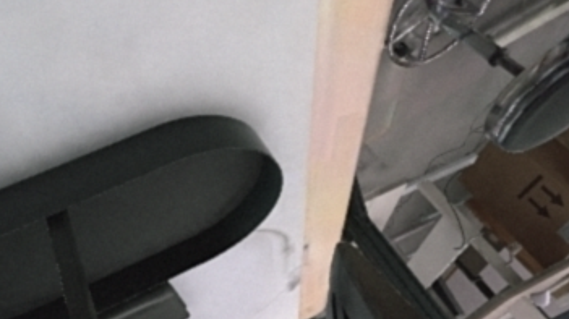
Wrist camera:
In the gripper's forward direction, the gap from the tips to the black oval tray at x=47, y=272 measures 13.8 centimeters.
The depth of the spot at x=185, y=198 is 33.3 centimeters.
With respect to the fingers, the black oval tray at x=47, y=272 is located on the left.
